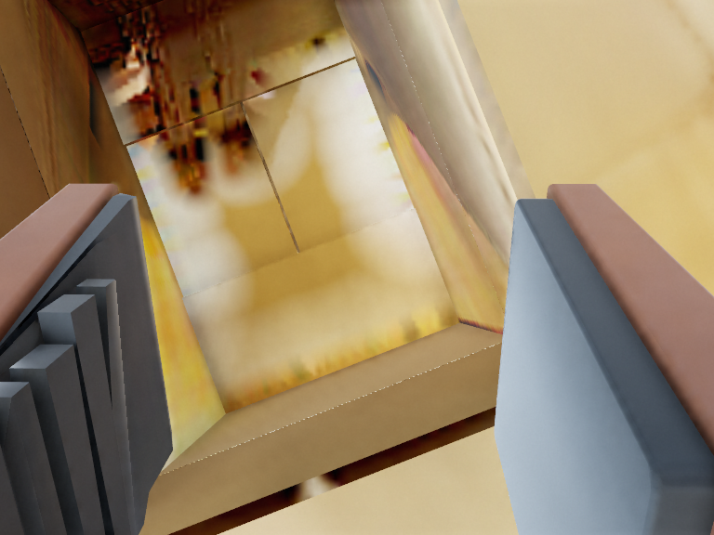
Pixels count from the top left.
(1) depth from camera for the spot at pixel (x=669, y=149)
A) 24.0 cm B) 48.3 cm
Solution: A)
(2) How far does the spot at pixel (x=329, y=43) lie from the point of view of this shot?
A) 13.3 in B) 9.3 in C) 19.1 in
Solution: B)
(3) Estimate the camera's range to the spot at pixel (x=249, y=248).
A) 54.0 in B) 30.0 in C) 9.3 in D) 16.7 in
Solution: C)
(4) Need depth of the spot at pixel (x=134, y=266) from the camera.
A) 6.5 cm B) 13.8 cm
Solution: A)
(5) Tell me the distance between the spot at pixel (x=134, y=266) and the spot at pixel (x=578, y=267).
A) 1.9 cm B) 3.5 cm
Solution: B)
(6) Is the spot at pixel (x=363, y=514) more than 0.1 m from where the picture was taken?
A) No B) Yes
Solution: B)
